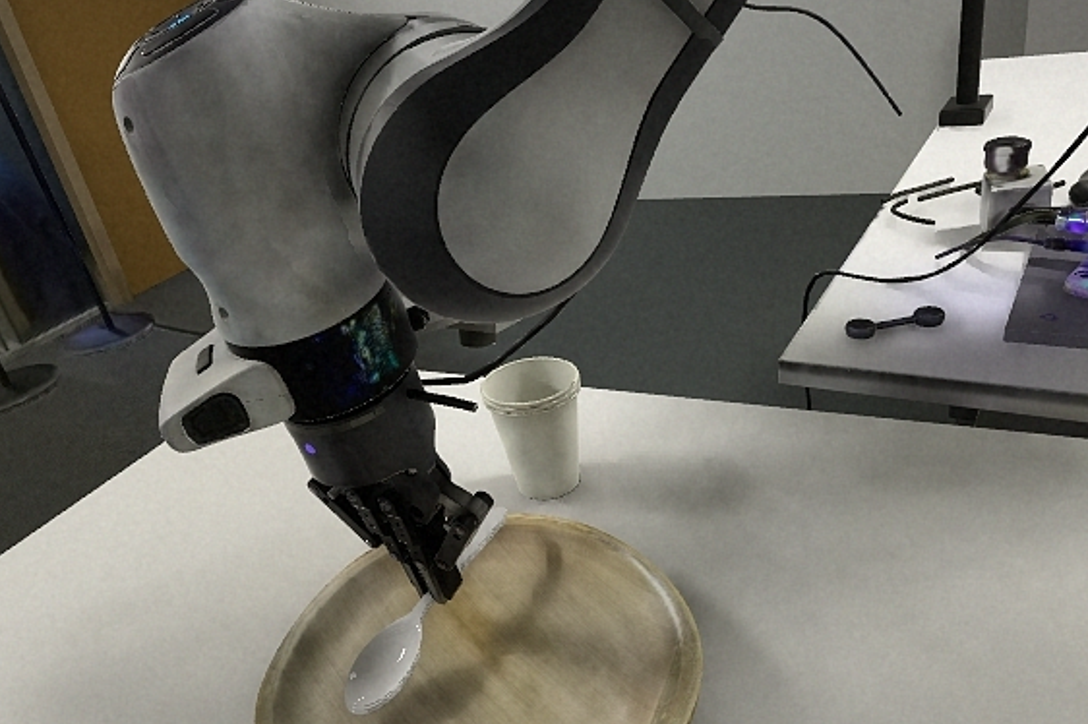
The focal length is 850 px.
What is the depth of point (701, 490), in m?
0.660
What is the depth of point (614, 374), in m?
2.398
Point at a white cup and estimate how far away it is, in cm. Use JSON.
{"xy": [535, 424], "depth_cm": 64.3}
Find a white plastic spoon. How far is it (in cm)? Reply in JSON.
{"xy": [362, 684], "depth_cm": 50.0}
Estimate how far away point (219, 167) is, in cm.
33.0
